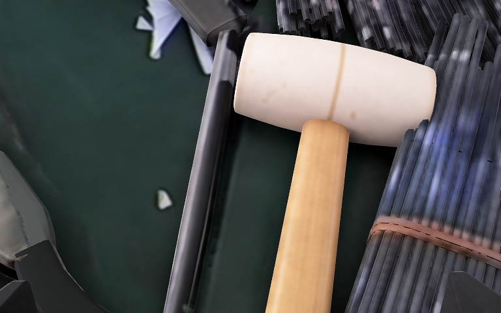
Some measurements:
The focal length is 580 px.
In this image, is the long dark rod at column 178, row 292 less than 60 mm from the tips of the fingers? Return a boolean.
False
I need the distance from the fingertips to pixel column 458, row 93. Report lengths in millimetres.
~183 mm.
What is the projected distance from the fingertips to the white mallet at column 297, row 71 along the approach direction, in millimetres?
~152 mm.
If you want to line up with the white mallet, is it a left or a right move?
Right.
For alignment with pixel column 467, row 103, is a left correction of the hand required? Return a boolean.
False
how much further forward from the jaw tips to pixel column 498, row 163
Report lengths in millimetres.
~121 mm.
